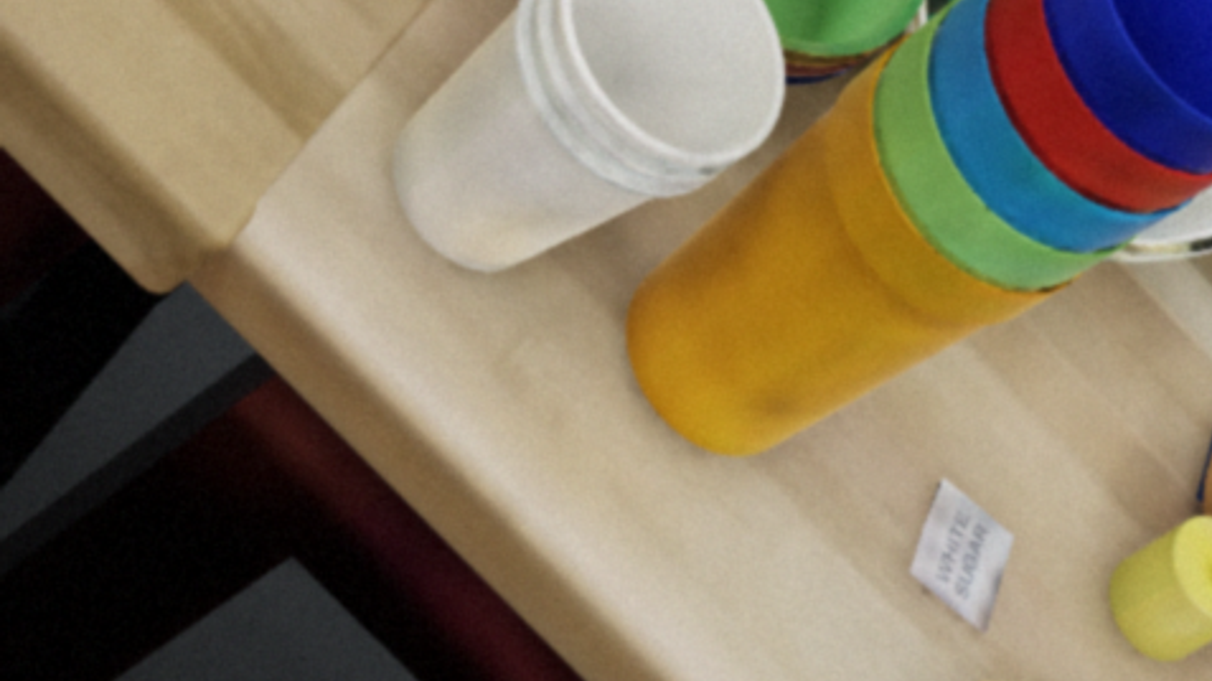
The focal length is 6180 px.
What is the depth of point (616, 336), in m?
1.916
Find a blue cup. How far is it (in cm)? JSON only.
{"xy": [1086, 227], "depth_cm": 178.4}
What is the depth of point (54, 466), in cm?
299.0
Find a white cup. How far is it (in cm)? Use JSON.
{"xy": [572, 125], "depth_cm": 181.4}
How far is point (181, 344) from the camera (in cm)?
307.2
